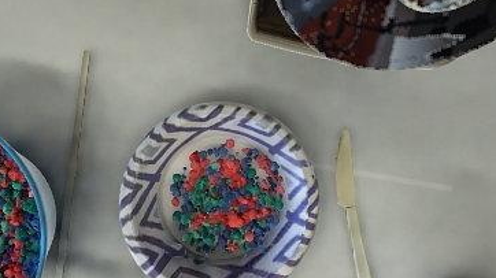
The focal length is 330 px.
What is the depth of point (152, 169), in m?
0.254
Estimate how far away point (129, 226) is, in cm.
24.0
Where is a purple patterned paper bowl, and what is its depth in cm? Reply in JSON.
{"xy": [160, 149], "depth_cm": 25.1}
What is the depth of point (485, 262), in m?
0.276
